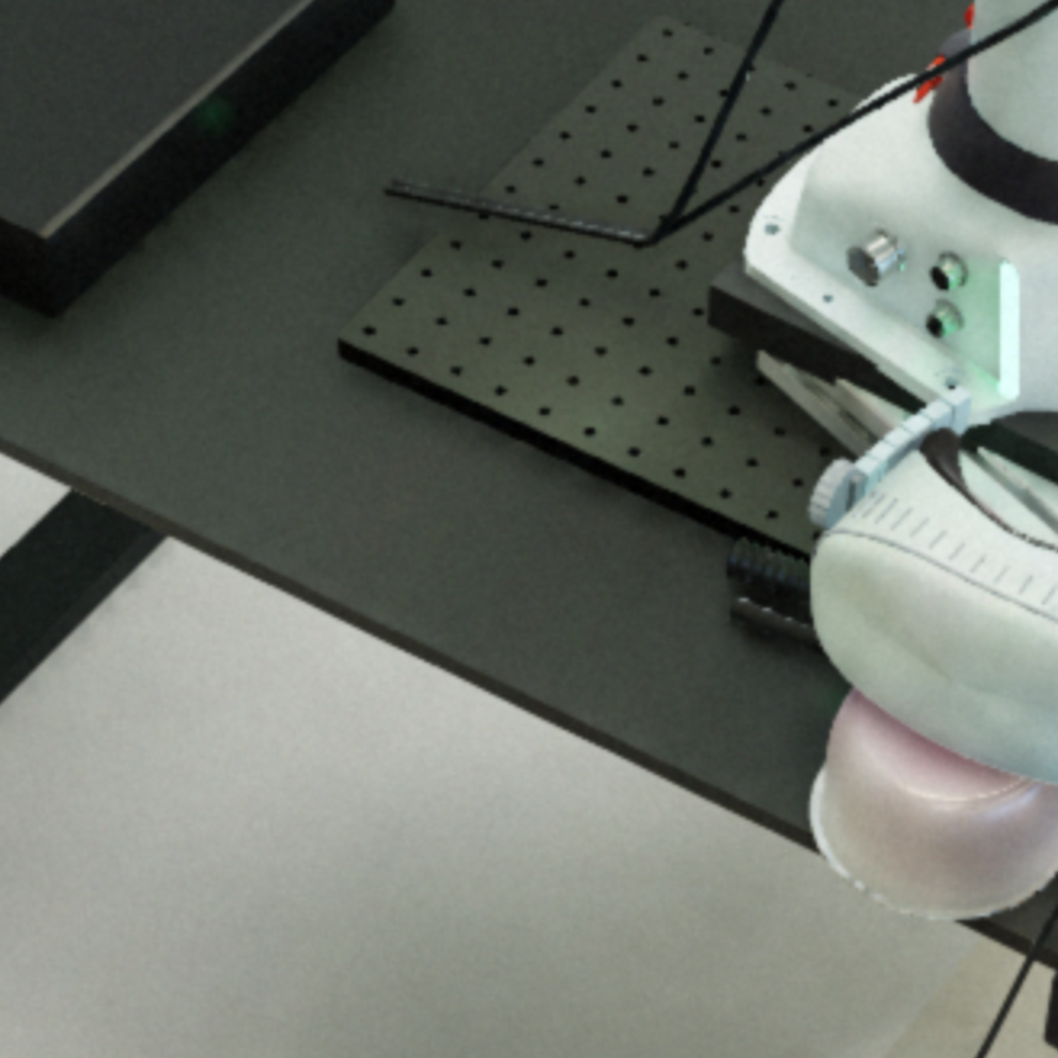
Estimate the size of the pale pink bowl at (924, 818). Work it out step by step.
Real size: about 11.2 cm
Opposite edges: (820, 774), (1047, 880)
Size in pixels = sqrt((1047 - 820)^2 + (880 - 774)^2) = 251 px
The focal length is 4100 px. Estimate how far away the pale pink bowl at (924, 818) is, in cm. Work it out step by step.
Depth = focal length * real size / size in pixels = 4100 * 11.2 / 251 = 182.9 cm
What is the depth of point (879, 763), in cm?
177.6
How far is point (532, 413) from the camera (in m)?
1.980
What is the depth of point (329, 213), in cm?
208.5
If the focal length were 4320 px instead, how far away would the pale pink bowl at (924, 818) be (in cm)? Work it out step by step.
Depth = focal length * real size / size in pixels = 4320 * 11.2 / 251 = 192.8 cm
